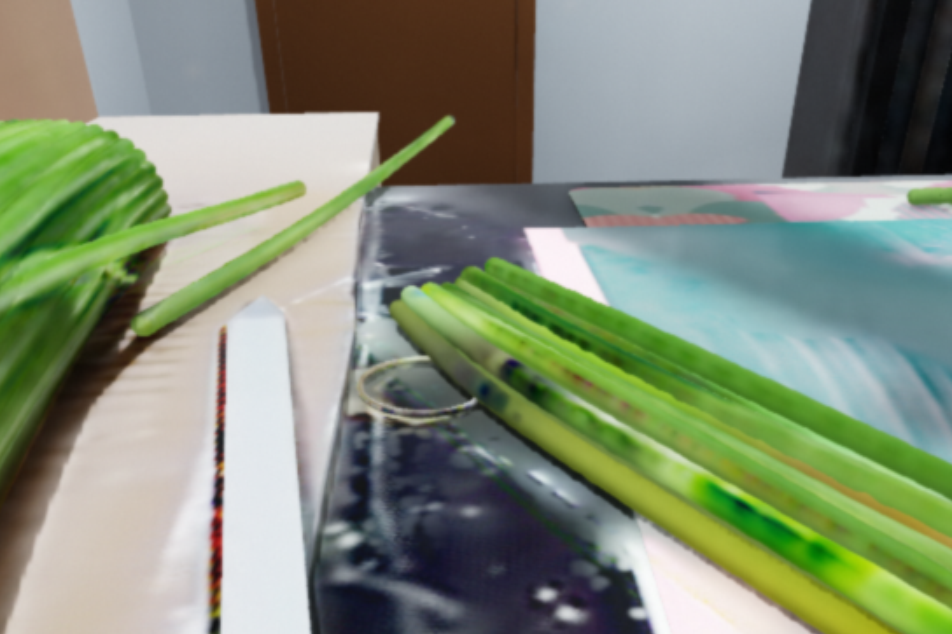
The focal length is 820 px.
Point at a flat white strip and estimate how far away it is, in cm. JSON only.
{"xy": [268, 624], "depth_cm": 11.7}
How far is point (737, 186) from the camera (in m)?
0.356
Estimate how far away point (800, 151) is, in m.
0.622
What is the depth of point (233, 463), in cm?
15.4
